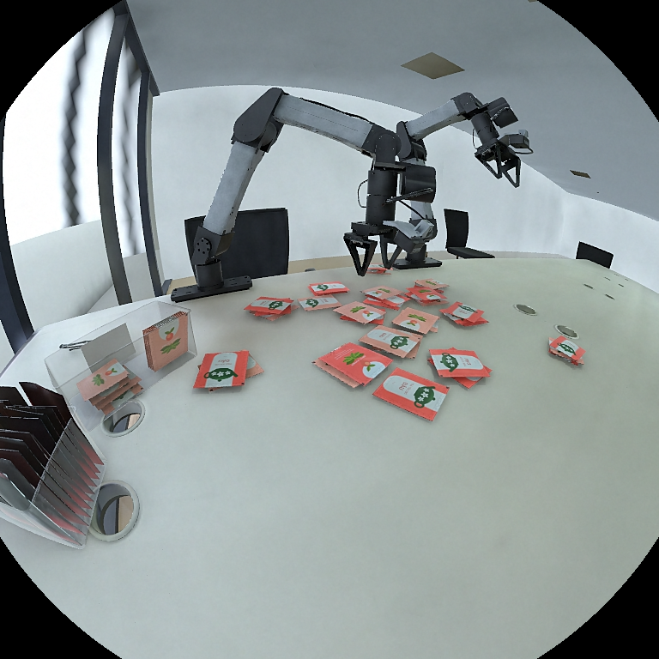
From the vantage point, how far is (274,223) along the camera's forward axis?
1139mm

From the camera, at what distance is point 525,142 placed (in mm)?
389

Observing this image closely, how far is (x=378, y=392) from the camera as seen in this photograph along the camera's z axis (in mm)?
298

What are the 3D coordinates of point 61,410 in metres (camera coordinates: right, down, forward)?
(-0.225, 0.068, 0.136)

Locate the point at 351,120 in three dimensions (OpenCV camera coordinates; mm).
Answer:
(39, -373, 377)

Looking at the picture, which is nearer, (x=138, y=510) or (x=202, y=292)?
(x=138, y=510)

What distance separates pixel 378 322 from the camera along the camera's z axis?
45.4cm

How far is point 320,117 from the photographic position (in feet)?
1.25

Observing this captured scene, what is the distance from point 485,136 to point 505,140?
5.5 cm

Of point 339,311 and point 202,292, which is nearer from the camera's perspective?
point 339,311

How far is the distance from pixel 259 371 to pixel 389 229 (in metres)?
0.35

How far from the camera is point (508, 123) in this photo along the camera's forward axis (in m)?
0.42

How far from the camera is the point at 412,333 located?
0.42m

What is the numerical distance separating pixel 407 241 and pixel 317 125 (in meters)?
0.27

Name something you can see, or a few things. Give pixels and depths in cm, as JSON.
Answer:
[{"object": "dark sachet", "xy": [36, 395], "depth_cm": 13.0}, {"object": "clear plastic container", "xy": [105, 380], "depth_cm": 22.6}, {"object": "red tea packet", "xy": [393, 390], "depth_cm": 29.9}, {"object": "pink tea packet", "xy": [402, 346], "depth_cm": 37.5}]

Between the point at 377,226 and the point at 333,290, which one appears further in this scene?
the point at 333,290

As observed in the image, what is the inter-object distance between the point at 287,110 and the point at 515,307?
65.4 centimetres

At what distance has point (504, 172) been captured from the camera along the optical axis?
521 mm
